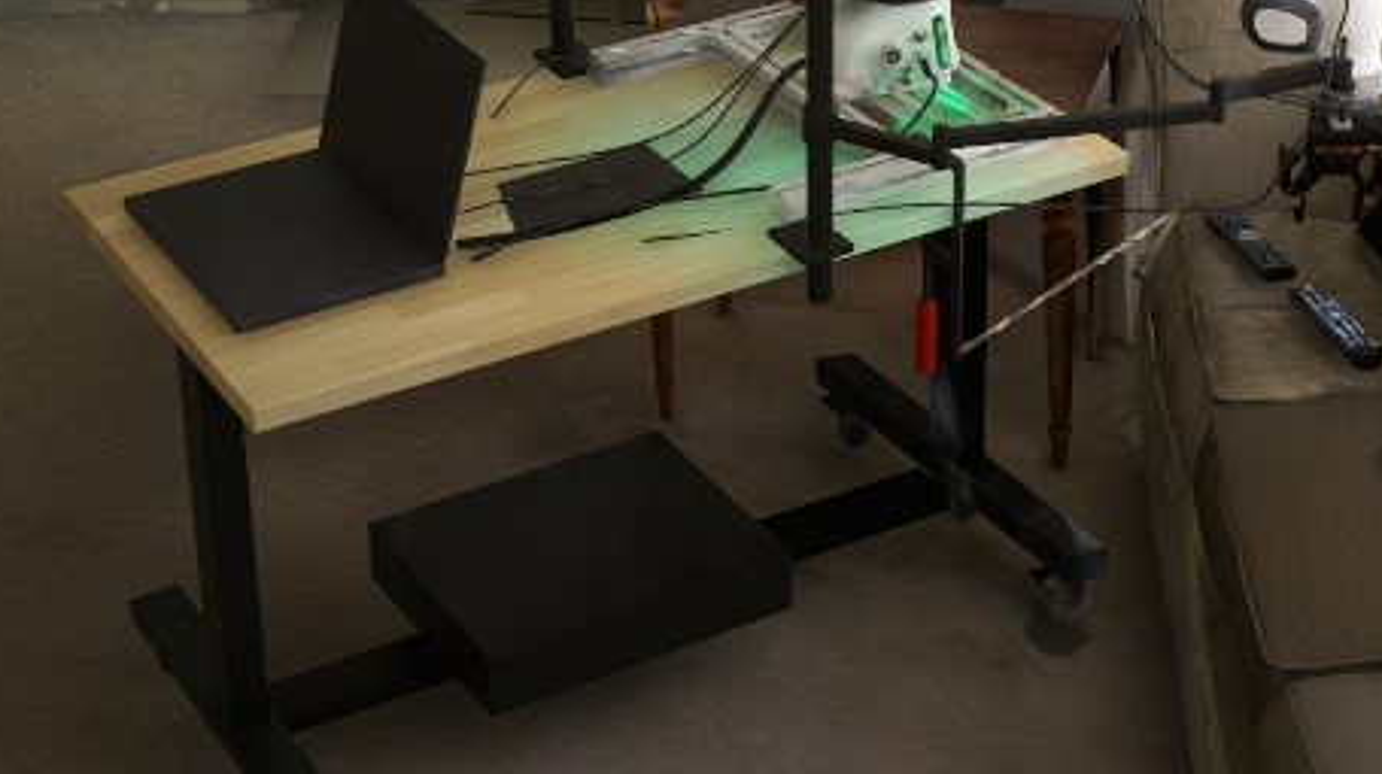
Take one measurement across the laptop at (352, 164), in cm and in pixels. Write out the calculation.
True size ≈ 41.1 cm
Opposite edges: (216, 309), (467, 45)
Size in pixels = √((467 - 216)² + (309 - 45)²) = 364 px
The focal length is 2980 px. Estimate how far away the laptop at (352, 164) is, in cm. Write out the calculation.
Distance = focal length × true size / size in pixels = 2980 × 41.1 / 364 = 336.5 cm
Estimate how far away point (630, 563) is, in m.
3.838
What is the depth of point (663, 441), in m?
4.106
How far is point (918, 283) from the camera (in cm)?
493.4
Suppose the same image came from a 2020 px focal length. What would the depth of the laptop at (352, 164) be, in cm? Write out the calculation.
Distance = focal length × true size / size in pixels = 2020 × 41.1 / 364 = 228.1 cm
